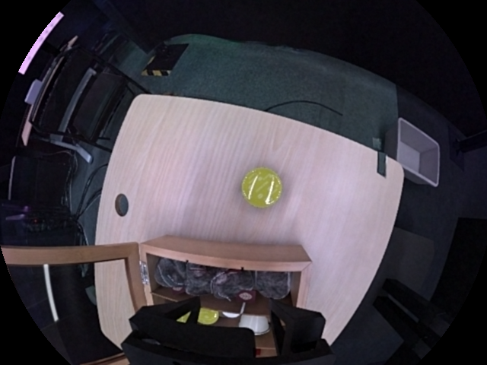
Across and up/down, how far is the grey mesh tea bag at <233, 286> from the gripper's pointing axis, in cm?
0.4 centimetres left, 1.2 centimetres down
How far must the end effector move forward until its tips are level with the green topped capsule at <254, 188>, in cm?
~7.3 centimetres
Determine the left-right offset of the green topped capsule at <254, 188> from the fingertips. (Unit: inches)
0.9 inches right
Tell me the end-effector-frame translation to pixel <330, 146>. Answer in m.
0.148 metres right, 0.185 metres up, 0.092 metres forward
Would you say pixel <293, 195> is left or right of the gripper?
right
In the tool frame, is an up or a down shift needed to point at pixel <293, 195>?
up
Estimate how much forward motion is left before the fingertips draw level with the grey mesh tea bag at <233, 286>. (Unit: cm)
~5.9 centimetres
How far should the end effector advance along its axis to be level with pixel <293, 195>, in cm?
~10.4 centimetres
